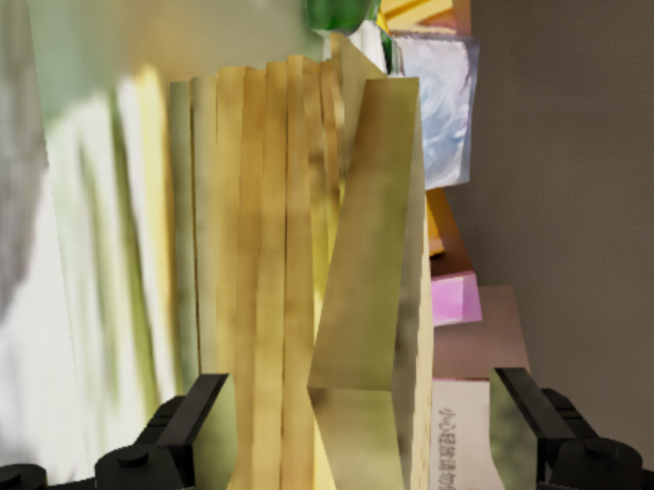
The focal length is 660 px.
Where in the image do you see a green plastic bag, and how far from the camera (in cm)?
[343,5], 39.2 cm

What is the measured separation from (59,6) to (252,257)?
87mm

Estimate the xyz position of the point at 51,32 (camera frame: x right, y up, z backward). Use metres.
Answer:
(-0.061, 0.047, -0.148)

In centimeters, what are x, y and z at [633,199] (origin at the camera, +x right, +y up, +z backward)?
(64.0, 9.5, -138.8)

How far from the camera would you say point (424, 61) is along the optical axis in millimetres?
961

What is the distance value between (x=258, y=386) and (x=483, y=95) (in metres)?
1.30

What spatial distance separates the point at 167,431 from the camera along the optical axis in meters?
0.12

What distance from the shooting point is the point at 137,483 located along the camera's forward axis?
10.0 centimetres

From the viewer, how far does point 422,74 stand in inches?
37.66

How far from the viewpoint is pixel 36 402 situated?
148 mm

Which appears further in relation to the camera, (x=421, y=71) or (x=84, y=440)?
(x=421, y=71)

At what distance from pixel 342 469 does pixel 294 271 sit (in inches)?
2.26

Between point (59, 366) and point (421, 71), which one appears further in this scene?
point (421, 71)

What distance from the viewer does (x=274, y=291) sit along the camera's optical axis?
0.20 metres

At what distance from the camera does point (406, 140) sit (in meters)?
0.21

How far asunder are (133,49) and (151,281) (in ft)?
0.22

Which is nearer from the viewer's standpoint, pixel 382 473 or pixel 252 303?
pixel 382 473

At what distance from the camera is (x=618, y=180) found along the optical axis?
1.39 m
